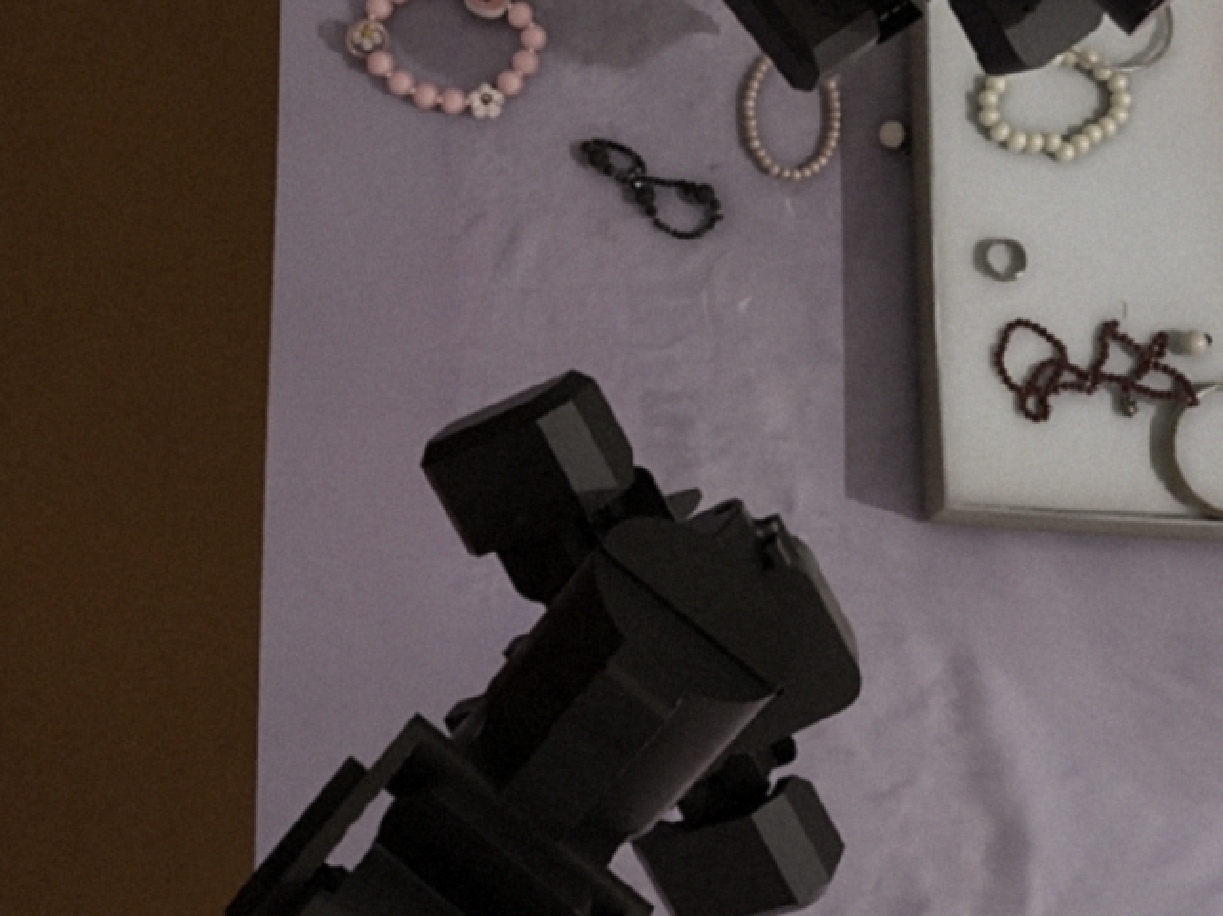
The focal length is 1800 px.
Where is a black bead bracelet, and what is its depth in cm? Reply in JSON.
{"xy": [596, 153], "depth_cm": 87.8}
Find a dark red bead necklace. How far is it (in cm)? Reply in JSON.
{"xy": [1128, 409], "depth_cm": 88.8}
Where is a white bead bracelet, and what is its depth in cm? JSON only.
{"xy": [1036, 140], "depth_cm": 91.8}
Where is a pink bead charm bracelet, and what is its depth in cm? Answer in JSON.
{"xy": [401, 83], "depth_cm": 86.9}
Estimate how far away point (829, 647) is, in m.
0.521
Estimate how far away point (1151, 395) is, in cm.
88.0
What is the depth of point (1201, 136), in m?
0.945
